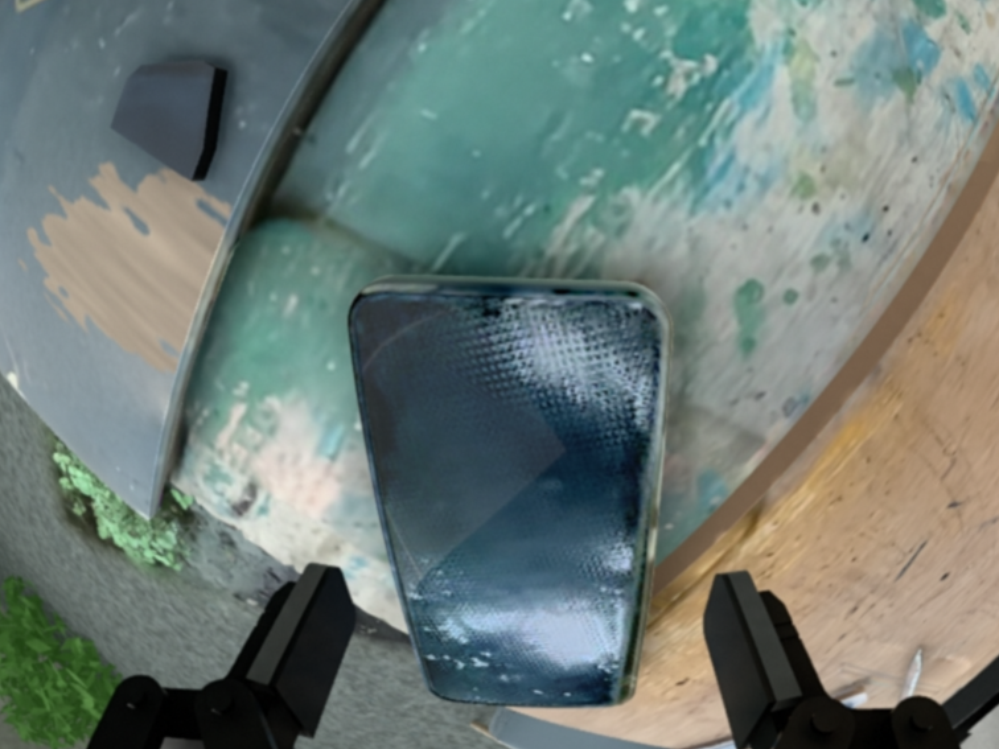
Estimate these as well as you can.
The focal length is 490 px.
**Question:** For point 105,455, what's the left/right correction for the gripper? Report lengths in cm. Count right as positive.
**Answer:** -16.1

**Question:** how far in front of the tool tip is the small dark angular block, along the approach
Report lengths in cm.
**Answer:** 1.9

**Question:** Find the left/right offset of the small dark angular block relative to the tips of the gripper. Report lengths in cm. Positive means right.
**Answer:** -9.9

